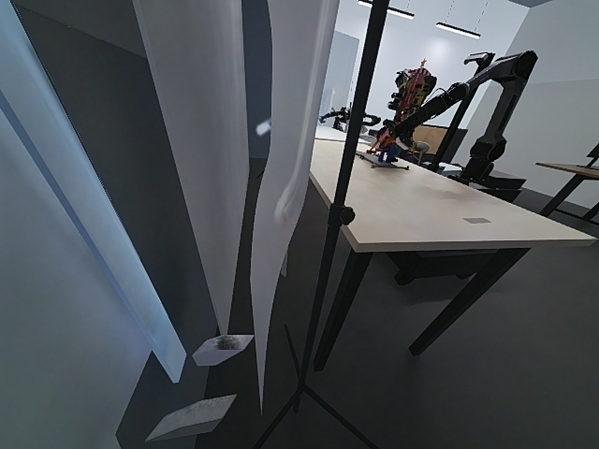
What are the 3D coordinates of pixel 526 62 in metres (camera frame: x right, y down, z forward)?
(0.728, -0.521, 0.578)

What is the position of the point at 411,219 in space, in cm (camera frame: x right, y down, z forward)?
(28.9, -1.3, 46.5)

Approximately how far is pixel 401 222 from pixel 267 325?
0.525m

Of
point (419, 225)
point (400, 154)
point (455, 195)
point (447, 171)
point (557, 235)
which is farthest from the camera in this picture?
point (447, 171)

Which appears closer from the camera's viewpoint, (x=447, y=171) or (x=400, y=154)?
(x=400, y=154)

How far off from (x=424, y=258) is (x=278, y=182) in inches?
39.97

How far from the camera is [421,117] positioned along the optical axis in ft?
2.257

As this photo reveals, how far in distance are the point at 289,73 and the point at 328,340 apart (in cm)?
89.6

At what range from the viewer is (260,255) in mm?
799

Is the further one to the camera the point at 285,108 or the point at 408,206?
the point at 285,108

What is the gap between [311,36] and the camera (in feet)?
1.198

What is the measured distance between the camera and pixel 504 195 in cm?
118.6

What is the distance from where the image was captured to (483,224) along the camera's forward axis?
0.486 m

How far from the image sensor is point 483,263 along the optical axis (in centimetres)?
127.8

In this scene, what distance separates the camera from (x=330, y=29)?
0.293 metres

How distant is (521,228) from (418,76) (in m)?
0.714

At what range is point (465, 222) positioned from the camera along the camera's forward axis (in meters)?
0.485

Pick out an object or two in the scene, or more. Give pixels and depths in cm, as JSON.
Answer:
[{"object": "large grey platform", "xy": [374, 159], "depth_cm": 98.3}, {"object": "curtain", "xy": [306, 45], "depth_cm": 39.2}]
